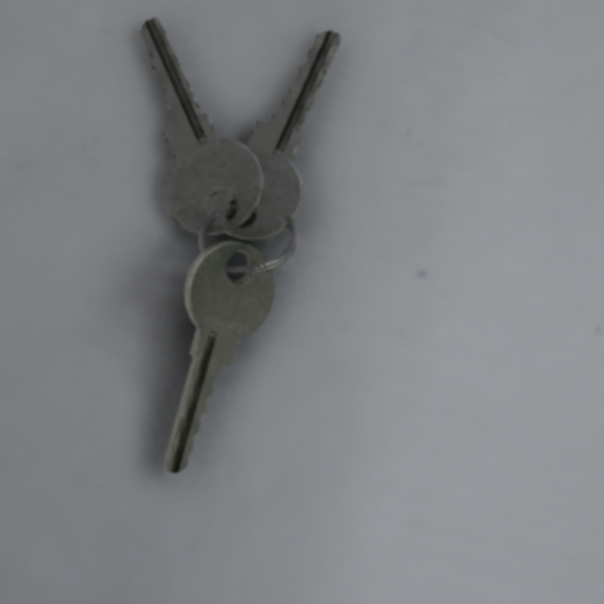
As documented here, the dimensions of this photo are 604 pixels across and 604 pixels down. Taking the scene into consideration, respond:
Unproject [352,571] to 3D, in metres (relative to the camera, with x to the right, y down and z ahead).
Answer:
(0.009, 0.050, 0.528)

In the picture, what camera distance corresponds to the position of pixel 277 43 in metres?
0.549

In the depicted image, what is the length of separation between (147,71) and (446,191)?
0.063 m

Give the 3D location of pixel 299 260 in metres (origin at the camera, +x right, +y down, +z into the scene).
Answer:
(0.000, -0.008, 0.540)

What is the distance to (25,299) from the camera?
21.24 inches

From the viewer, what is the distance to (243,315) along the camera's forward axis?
53.3 cm

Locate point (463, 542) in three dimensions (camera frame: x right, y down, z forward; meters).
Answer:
(0.030, 0.045, 0.528)

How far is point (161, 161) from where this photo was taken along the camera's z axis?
545 mm

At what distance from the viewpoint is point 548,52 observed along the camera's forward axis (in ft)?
1.797

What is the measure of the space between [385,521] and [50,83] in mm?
107

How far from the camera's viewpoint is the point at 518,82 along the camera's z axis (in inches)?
21.52

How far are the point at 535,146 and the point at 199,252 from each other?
2.67 inches

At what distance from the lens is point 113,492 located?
0.532 metres

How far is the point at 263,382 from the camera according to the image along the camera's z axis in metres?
0.535

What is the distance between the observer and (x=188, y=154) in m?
0.542

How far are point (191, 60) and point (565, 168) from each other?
75mm
